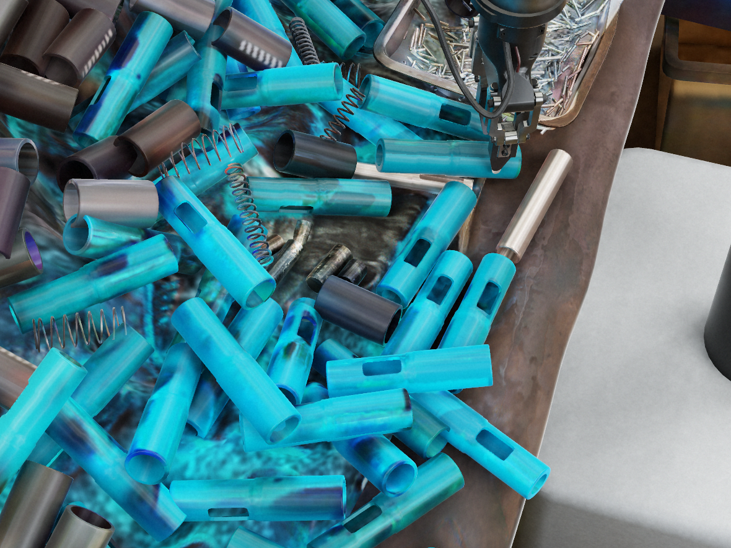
> What's the depth to the bright blue sleeve near (437, 367)?
a. 96.9 cm b. 59.8 cm
a. 96.9 cm
> Give the 3D distance separating the point at (277, 325) and the metal tray near (595, 67).
a. 80.4 cm b. 16.9 cm c. 175.4 cm d. 36.8 cm
d. 36.8 cm
> What is the depth value of the silver metal tube near (551, 166)?
a. 56.6 cm b. 79.6 cm c. 111.9 cm d. 40.2 cm
c. 111.9 cm
> What is the distance between the camera and the metal tray near (595, 67)?
a. 65.3 cm b. 116.8 cm
b. 116.8 cm
> What's the z-distance of the point at (615, 25) from the camera?
a. 119.8 cm b. 237.9 cm
a. 119.8 cm
